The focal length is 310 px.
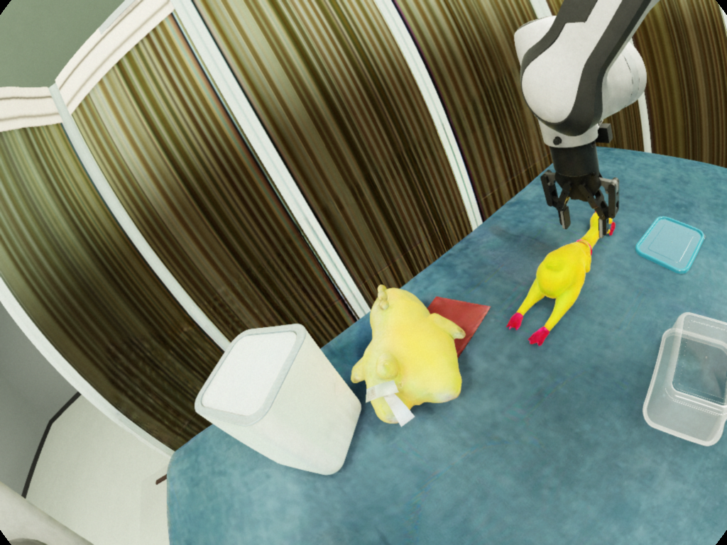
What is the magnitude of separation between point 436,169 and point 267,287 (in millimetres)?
653

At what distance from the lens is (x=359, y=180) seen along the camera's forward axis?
84.6cm

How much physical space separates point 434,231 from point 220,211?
2.214 ft

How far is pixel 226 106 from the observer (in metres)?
0.651

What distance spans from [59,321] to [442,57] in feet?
3.969

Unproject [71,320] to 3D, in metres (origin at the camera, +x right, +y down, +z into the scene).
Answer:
(-0.646, 0.106, 0.454)

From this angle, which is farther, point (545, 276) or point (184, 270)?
point (184, 270)

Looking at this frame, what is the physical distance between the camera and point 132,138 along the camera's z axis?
2.119 feet

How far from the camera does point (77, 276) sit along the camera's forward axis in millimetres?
514

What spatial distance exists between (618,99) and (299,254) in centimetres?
83.1

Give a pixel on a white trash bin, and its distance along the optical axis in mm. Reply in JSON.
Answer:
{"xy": [271, 380], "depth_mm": 297}

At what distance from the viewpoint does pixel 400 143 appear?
2.770 feet

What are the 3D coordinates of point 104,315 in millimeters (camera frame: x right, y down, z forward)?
(-639, 106, 561)

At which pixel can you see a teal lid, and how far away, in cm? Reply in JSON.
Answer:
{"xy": [679, 252], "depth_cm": 31.2}

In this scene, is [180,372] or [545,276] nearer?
[545,276]

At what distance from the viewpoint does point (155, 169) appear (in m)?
0.705

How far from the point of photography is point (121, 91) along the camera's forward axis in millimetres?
570

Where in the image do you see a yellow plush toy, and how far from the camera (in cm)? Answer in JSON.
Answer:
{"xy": [417, 358], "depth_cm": 34.3}

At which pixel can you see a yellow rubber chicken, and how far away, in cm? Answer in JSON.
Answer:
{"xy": [573, 262], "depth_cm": 37.5}

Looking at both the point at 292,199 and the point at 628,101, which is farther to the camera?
the point at 292,199

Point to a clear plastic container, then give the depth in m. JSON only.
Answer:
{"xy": [671, 405], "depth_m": 0.169}

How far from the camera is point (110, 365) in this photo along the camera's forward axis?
0.518 metres
